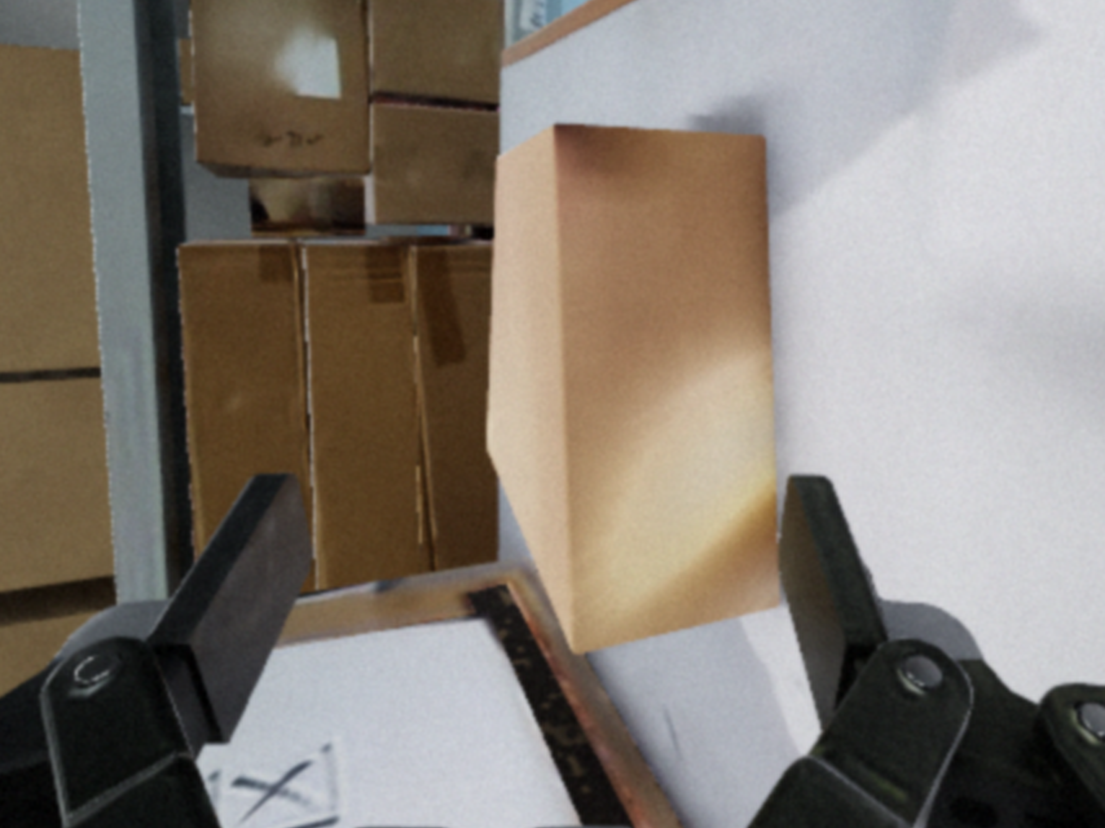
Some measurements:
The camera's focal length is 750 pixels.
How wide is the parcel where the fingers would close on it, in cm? The parcel: about 12.0 centimeters.
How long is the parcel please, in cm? I'd put the parcel at 17.7 centimeters.
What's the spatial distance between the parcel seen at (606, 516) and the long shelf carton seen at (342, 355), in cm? The distance is about 80.4 centimeters.
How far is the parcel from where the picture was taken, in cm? Around 25.6 centimeters.
